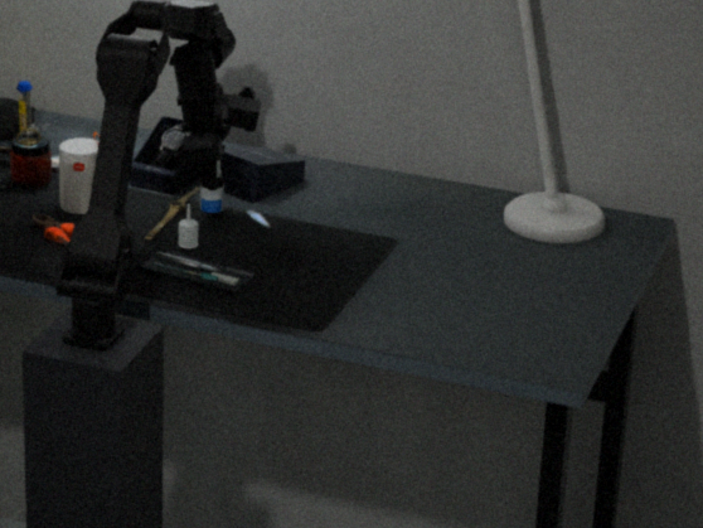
The depth at point (615, 90) is 11.0 feet.
The estimated depth of point (450, 52) from the camera is 11.2 feet.
Measured from the camera, point (542, 465) is 10.0 feet away.
Seen from the camera, the desk lamp at (557, 224) lies at a depth of 10.9 feet.
The depth of point (93, 340) is 9.6 feet.
